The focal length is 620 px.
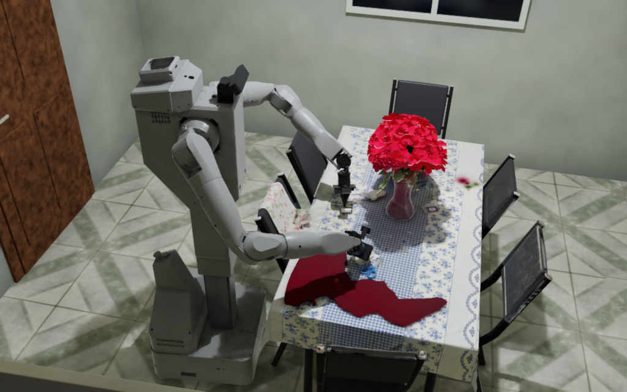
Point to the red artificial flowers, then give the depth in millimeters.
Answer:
(396, 139), 2691 millimeters

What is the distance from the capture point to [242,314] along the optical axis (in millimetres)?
3171

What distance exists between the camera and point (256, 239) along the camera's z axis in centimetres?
222.7

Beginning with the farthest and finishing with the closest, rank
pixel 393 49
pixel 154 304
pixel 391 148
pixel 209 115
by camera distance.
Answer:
pixel 393 49 > pixel 154 304 > pixel 391 148 > pixel 209 115

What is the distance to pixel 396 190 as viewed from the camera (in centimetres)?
284.5

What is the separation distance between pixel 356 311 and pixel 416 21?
8.352 ft

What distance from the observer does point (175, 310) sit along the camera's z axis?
2947 mm

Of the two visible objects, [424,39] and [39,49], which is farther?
[424,39]

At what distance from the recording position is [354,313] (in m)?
2.411

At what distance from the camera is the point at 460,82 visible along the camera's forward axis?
14.643 ft

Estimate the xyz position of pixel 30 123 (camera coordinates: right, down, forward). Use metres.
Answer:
(-1.617, -0.415, 3.531)

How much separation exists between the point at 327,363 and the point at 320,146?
3.520 feet

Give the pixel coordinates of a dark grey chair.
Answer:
(409, 97)

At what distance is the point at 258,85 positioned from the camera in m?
2.799

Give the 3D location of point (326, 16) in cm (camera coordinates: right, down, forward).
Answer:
(9.4, -127.2, 438.5)

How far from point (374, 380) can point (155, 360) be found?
122.1cm

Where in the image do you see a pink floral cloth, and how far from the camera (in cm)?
[281, 215], 281.1 cm

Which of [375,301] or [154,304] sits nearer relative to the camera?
[375,301]

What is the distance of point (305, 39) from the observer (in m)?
4.519

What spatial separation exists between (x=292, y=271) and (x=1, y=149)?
1.823m

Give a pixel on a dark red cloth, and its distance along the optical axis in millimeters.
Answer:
(305,276), 2554 millimeters
